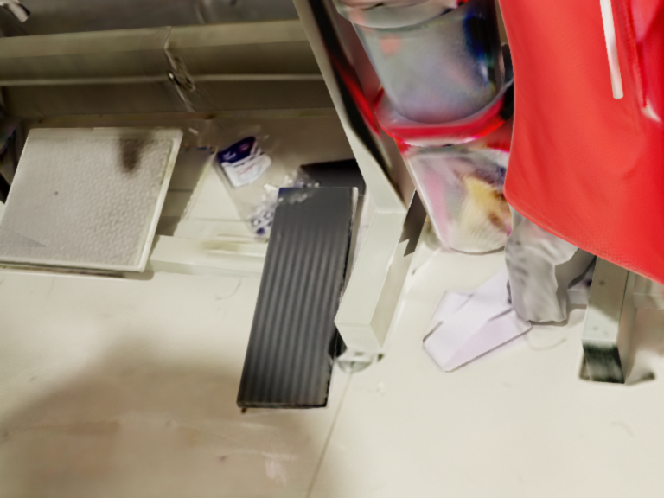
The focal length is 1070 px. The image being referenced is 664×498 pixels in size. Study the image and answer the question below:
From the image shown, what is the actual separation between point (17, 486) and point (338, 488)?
397mm

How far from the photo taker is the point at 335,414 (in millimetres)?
1177

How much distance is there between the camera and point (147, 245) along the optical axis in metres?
1.39

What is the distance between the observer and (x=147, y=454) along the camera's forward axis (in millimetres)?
1221

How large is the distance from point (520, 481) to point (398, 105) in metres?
0.40

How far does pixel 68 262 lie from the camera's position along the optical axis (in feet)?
4.70

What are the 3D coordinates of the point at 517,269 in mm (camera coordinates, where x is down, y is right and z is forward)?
(21, 193, 1119)

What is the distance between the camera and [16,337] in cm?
142.2

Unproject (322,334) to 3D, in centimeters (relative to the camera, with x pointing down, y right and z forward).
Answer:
(9.8, -1.1, 124.1)

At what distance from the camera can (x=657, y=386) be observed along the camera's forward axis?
1078 millimetres

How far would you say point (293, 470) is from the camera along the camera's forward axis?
1.15m

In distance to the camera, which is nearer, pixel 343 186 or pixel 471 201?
pixel 471 201

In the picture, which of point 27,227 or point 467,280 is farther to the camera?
point 27,227

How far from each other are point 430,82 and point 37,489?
0.64m

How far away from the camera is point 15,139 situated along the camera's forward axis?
1743 millimetres

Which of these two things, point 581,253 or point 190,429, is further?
point 190,429

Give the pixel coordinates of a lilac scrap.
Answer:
[475, 328]

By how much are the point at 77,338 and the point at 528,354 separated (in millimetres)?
587
